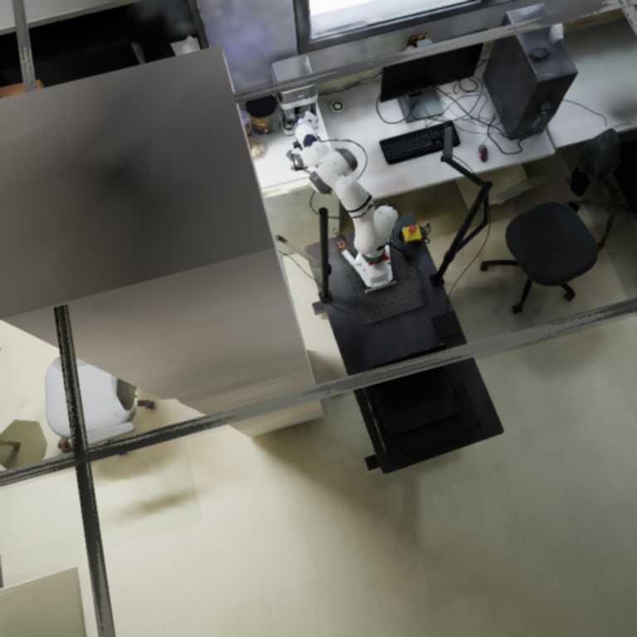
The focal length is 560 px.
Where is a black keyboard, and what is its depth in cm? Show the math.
Position in the image: (413, 143)
Edge pixels: (383, 153), (456, 132)
Span in pixels = √((456 - 383)² + (153 - 132)²) = 76 px
Actual span ≈ 45.1 cm
Distance from the camera = focal length × actual span / span in pixels = 560 × 45.1 / 76 = 332.3 cm
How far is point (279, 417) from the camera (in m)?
3.012
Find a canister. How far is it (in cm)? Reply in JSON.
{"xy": [258, 123], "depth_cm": 304.8}
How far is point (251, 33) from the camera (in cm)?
270.1
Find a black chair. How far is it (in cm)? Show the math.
Position in the image: (552, 227)
Edge pixels: (518, 214), (554, 286)
Span in pixels = √((554 - 518)² + (286 - 214)²) = 80 px
Actual span ≈ 48.1 cm
Distance from the camera = focal length × actual span / span in pixels = 560 × 48.1 / 80 = 336.7 cm
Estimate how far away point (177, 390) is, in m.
1.812
